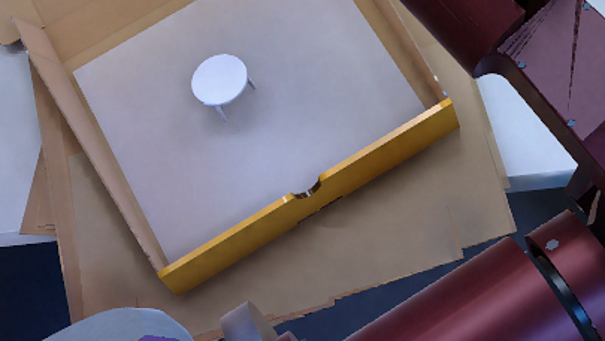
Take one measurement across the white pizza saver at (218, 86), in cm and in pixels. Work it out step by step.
Physical size ≈ 4.3 cm
Edges: (204, 103), (241, 61)
Apparent size = √((241 − 204)² + (103 − 61)²) = 56 px
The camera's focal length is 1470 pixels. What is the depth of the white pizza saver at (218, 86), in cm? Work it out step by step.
Distance = focal length × physical size ÷ apparent size = 1470 × 4.3 ÷ 56 = 112.9 cm
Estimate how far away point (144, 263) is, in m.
1.097
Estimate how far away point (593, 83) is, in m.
0.660
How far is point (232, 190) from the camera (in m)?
1.108
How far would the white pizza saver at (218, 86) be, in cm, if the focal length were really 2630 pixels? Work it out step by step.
Distance = focal length × physical size ÷ apparent size = 2630 × 4.3 ÷ 56 = 201.9 cm
